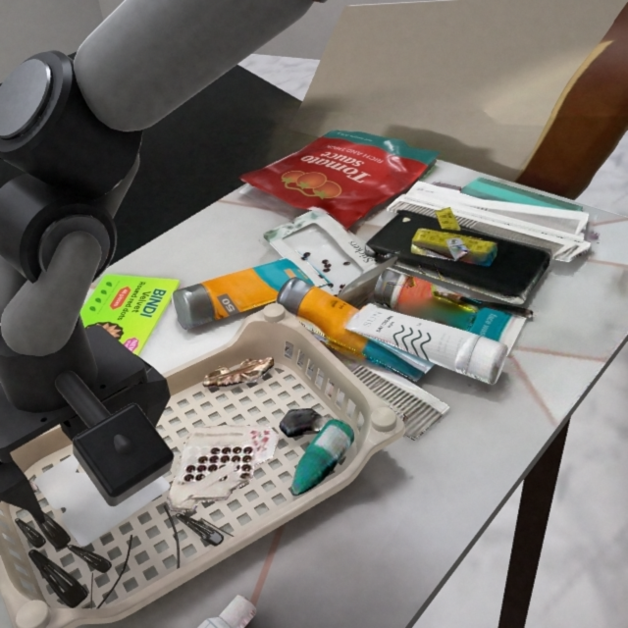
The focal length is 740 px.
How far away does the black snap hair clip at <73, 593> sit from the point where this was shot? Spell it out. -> forty-eight centimetres
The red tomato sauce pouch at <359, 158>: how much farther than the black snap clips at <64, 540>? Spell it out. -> thirty-six centimetres
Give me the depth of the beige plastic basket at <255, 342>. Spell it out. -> sixty-three centimetres
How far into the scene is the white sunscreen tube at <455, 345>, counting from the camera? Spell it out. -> fifty-nine centimetres
